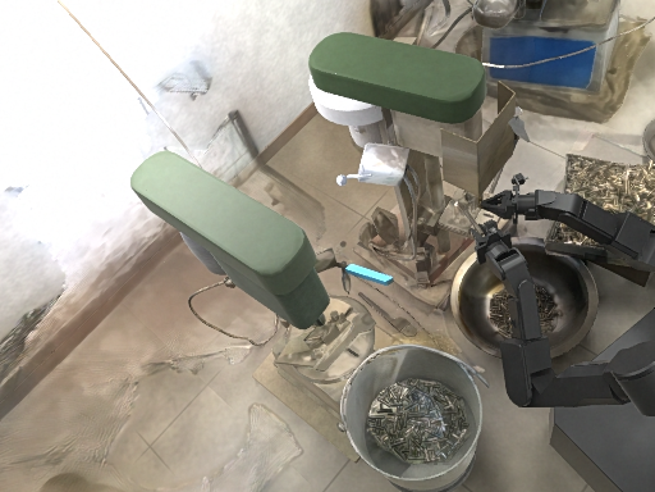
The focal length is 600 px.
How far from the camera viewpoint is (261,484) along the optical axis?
1992 mm

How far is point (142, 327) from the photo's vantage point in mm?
2455

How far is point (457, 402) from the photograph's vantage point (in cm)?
181.3

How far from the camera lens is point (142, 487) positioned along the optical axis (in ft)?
6.842

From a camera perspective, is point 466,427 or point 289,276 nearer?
point 289,276

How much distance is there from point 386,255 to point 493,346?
1.570 ft

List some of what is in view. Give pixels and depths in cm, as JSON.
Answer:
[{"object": "green press machine", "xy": [415, 86], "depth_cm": 141.8}, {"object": "green drill press", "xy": [251, 265], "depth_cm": 127.6}, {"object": "grey bucket", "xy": [380, 372], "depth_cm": 180.6}]

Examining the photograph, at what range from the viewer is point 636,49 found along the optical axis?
2.593 m

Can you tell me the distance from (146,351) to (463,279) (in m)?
1.266

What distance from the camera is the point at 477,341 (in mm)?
1967

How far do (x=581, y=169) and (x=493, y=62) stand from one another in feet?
2.557

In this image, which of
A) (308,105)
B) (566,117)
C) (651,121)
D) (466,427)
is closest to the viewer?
(466,427)

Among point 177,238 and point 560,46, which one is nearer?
point 560,46

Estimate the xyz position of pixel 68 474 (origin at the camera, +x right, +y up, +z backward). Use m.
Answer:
(-0.940, -0.829, -2.179)

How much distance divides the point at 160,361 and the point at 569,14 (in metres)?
2.079

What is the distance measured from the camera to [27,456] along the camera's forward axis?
225.9cm

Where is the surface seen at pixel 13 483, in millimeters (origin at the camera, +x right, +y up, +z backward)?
(-1158, -875, -2213)

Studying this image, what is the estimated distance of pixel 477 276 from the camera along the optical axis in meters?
2.152
